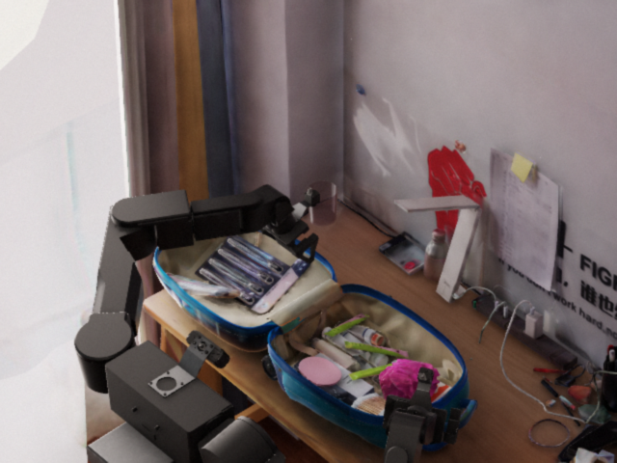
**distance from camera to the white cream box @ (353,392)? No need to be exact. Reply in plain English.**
Roughly 4.3 meters.

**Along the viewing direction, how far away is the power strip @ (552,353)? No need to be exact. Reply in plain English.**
Roughly 4.4 meters from the viewpoint.

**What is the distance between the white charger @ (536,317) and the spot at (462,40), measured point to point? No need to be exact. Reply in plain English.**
Close to 0.6 meters.

